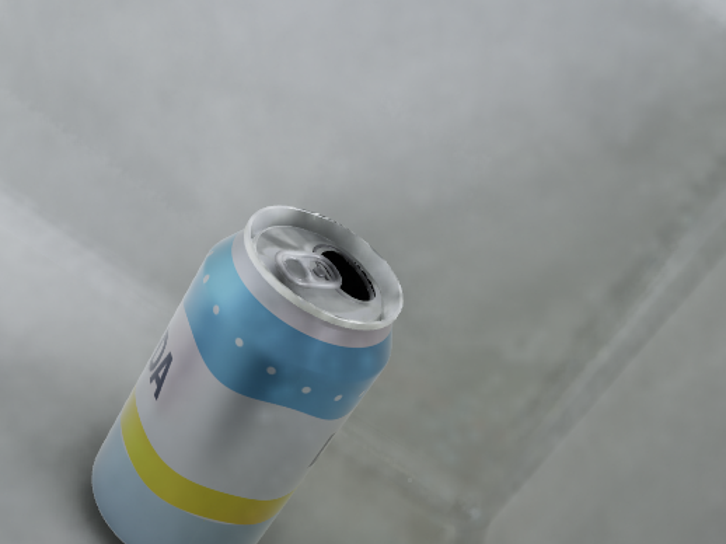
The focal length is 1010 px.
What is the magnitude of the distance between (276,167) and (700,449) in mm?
209

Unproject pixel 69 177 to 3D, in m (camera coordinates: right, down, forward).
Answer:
(-0.130, -0.042, 0.439)

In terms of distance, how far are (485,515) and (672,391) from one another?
134 millimetres

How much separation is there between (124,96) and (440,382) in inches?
7.14

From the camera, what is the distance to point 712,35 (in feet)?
1.201

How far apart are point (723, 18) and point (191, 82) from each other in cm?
20.5

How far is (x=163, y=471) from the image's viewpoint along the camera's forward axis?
0.316 meters

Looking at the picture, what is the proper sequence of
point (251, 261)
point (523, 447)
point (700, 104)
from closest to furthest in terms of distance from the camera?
point (251, 261) → point (700, 104) → point (523, 447)

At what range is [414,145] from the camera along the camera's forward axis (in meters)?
0.406

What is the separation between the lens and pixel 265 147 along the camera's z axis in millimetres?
418

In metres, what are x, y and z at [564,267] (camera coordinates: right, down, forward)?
(0.080, -0.002, 0.408)

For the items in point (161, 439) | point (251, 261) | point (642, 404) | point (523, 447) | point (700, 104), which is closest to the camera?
point (251, 261)

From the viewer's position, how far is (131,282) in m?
0.448

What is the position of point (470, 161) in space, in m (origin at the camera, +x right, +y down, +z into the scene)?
(0.042, -0.044, 0.404)

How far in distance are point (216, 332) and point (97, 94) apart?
0.175m

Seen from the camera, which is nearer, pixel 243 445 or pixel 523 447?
pixel 243 445

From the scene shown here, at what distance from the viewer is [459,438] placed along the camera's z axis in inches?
17.34

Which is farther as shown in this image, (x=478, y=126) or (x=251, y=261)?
(x=478, y=126)

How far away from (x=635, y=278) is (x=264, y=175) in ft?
0.511

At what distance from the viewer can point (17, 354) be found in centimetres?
38.9

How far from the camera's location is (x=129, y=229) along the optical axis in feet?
1.447

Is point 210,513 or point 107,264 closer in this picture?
point 210,513

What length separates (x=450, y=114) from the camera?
400mm
